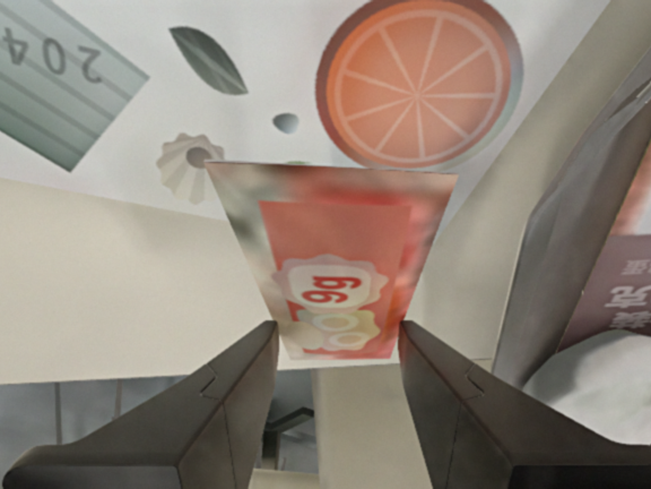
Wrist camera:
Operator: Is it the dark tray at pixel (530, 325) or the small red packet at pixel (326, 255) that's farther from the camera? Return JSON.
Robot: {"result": "dark tray"}
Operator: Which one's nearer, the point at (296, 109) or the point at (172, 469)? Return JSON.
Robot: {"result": "point at (172, 469)"}
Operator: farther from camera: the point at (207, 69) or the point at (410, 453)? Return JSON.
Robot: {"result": "point at (410, 453)"}
